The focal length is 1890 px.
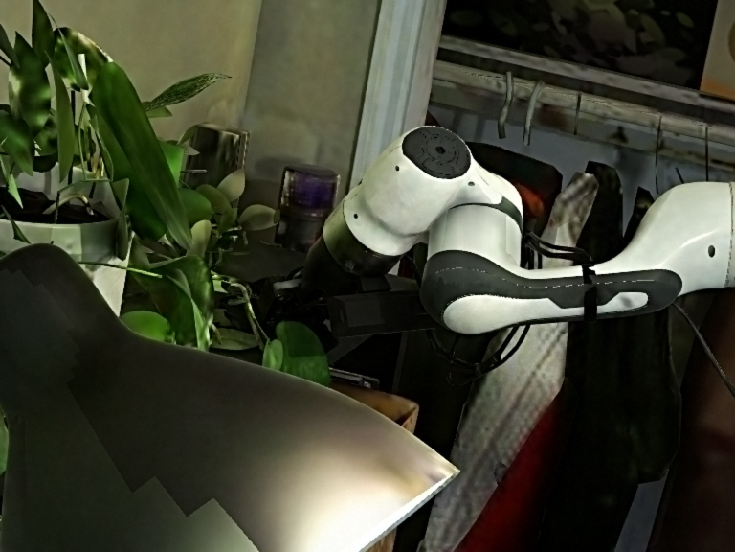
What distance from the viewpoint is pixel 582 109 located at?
3.26 meters

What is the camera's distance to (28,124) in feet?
5.70

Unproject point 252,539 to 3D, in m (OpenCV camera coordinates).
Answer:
(-0.063, 0.144, 1.034)

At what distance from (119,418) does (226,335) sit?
1017 mm

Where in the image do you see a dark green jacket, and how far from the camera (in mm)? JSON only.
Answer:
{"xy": [655, 442], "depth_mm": 3085}

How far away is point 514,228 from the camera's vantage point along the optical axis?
76.64 inches

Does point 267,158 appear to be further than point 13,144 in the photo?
Yes

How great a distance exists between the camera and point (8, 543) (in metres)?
1.12

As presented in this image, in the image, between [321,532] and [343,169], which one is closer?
[321,532]

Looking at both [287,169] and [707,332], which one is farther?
[707,332]

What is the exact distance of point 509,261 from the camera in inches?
75.08

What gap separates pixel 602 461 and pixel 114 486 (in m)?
2.10

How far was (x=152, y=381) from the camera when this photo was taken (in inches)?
44.26

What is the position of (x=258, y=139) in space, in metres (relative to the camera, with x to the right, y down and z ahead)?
(-0.172, -0.216, 3.001)

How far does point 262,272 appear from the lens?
97.60 inches

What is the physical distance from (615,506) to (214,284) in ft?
3.84

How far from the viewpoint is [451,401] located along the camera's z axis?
318.8cm

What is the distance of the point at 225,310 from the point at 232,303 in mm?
109

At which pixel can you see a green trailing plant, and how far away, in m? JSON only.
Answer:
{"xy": [29, 150], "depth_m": 1.726}
